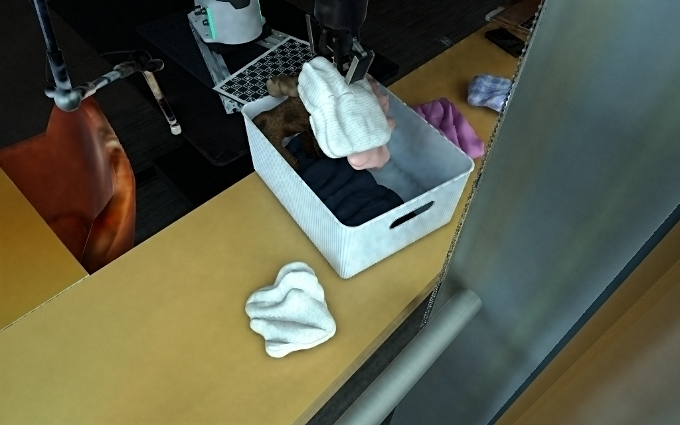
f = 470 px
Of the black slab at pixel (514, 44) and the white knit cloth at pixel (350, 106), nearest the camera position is the white knit cloth.
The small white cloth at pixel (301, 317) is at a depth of 30.0 inches.
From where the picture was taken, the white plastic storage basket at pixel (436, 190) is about 31.8 inches away.
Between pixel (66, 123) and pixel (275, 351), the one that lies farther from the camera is pixel (66, 123).
